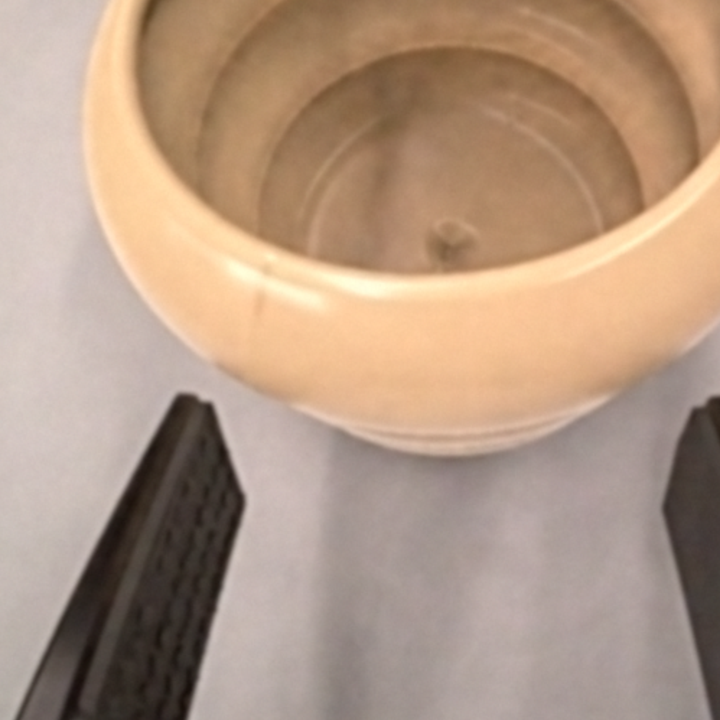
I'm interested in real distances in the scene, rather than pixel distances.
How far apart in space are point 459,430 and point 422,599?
9.3 cm

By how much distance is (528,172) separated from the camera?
0.161 m

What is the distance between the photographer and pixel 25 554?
16.7 cm

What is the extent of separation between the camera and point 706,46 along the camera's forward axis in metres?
0.087

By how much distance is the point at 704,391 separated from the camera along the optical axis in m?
0.147

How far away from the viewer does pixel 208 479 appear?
0.312 ft

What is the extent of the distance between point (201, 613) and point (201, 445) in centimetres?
2.5

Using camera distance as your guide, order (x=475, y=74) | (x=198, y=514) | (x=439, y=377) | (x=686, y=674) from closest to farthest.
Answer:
1. (x=439, y=377)
2. (x=198, y=514)
3. (x=686, y=674)
4. (x=475, y=74)

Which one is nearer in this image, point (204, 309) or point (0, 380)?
point (204, 309)

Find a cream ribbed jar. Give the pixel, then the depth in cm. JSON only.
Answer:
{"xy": [362, 107], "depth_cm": 16.7}

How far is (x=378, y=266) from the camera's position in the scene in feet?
0.534

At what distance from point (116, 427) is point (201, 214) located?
0.398ft

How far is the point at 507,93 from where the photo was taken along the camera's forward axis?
6.35 inches

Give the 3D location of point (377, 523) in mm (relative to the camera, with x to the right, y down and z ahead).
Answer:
(3, 39, 154)

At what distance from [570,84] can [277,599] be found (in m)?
0.149

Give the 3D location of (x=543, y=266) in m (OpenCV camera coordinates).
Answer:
(0.017, -0.008, 0.058)

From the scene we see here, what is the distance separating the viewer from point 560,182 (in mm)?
160
